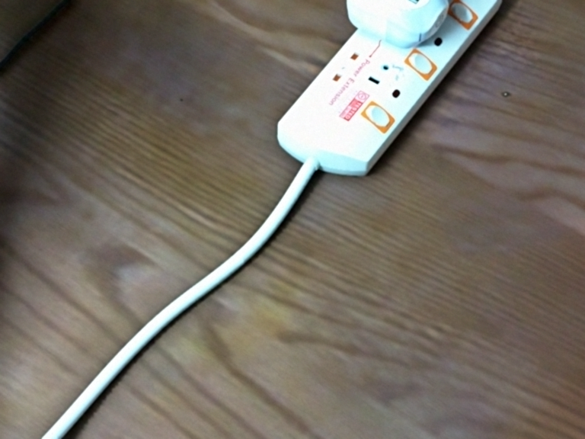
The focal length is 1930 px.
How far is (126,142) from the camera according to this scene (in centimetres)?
128.8

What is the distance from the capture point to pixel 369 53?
1.30m

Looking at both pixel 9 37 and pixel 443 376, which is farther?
pixel 9 37

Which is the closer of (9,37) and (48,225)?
(48,225)

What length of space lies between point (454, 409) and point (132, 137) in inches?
11.39

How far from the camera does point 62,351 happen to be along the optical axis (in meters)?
1.20

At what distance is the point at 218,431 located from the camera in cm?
116.9

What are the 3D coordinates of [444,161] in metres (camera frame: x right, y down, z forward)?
(0.101, -0.039, 1.285)

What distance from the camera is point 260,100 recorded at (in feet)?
4.30

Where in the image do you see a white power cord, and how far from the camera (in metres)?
(201, 286), 1.215 metres

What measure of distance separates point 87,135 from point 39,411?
0.21 meters

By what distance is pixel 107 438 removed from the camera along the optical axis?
1.17 metres

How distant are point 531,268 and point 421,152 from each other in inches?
4.47

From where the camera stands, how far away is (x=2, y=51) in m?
1.33

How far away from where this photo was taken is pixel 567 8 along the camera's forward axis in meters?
1.36

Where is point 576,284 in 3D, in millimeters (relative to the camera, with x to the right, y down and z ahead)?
(181, 42, 1233)

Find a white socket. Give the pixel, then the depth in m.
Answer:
[361, 97], 1.278 m

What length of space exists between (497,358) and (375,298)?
87 mm
